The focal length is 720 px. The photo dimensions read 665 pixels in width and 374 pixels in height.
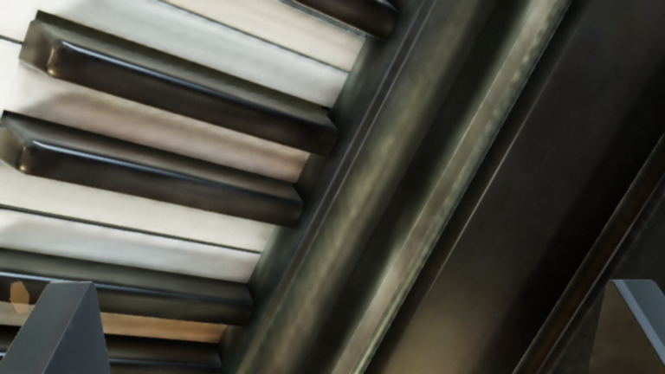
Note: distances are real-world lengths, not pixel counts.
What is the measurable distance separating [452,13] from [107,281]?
13.2 cm

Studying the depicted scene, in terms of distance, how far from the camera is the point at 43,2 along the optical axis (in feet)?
0.608

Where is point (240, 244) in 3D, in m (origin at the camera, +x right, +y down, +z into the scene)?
(-0.032, 0.020, 0.251)

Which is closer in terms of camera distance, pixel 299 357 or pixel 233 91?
pixel 233 91

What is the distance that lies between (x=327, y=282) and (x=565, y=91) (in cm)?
10.0

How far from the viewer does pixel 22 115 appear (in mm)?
200

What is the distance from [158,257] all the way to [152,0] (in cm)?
8.5

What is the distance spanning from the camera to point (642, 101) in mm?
169

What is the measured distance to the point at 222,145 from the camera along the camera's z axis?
9.03 inches

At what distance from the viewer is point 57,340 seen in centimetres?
10.4

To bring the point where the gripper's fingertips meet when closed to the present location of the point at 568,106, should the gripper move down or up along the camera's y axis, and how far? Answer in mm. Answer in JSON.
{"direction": "up", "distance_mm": 37}

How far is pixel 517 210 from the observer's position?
0.181m

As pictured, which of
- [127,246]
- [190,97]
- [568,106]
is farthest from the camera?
[127,246]

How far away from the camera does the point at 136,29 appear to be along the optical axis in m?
0.199

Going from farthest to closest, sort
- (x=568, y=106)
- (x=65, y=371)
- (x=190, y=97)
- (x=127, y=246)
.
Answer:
(x=127, y=246)
(x=190, y=97)
(x=568, y=106)
(x=65, y=371)

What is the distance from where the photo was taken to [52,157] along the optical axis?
19.3 cm

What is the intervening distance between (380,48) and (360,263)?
2.67 inches

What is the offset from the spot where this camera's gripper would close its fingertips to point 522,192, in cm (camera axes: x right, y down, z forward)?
(4.4, -1.7, 4.3)

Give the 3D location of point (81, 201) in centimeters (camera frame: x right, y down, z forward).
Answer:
(-7.5, 0.4, 21.6)

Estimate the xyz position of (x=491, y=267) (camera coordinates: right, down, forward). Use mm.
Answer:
(41, 21, 185)

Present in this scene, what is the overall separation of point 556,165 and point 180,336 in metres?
0.149

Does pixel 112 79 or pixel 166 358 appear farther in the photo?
pixel 166 358

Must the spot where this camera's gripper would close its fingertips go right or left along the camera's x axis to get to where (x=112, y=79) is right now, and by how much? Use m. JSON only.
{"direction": "left", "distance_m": 0.061}

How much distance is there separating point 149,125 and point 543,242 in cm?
11.7

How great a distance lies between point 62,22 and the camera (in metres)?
0.197

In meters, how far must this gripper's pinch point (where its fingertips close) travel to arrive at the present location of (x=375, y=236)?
0.089

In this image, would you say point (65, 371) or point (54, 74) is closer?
point (65, 371)
